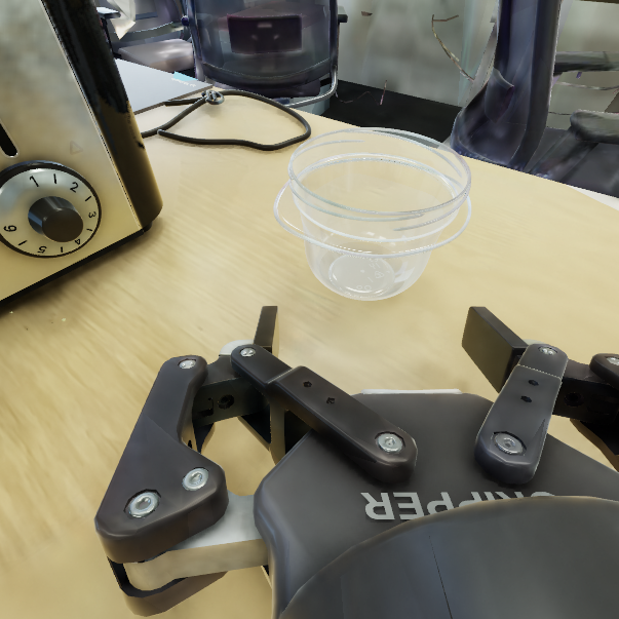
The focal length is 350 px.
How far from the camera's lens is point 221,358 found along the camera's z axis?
0.398 ft

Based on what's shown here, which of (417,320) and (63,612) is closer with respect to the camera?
(63,612)

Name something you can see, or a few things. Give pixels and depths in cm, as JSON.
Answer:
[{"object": "small clear cup", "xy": [345, 219], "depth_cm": 14.7}, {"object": "power cord", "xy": [203, 101], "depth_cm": 40.2}]

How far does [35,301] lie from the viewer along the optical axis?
209 mm

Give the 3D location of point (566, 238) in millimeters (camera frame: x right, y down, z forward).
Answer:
(184, -51, 248)

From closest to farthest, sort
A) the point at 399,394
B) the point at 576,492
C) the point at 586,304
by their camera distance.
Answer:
the point at 576,492
the point at 399,394
the point at 586,304

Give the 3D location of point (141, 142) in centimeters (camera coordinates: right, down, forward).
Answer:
(-10.5, -10.5, 21.8)

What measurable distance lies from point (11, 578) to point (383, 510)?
14.0 centimetres

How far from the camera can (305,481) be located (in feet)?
0.244

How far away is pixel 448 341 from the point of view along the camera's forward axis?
188 millimetres

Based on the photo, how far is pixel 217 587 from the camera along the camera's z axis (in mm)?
120

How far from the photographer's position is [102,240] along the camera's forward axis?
218 millimetres

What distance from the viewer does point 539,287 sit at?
0.706 ft

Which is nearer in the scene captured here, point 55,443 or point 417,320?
point 55,443

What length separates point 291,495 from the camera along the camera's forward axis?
72 mm

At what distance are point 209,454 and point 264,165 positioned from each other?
0.260 m

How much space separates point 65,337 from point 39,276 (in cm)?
4.1
